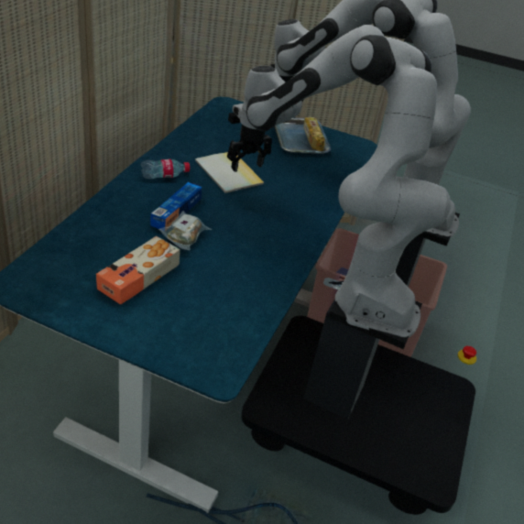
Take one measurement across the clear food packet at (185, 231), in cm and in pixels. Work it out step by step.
True size ≈ 8.6 cm
Opposite edges: (175, 219), (195, 241)
Size in pixels = sqrt((195 - 175)^2 + (241 - 219)^2) = 30 px
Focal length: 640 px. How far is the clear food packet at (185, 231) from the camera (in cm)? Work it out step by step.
Depth = focal length * true size / size in pixels = 640 * 8.6 / 30 = 183.5 cm
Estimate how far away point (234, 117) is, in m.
1.957
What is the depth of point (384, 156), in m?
1.450
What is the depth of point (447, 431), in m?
2.156
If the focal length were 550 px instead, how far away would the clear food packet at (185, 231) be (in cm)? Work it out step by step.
Depth = focal length * true size / size in pixels = 550 * 8.6 / 30 = 157.7 cm
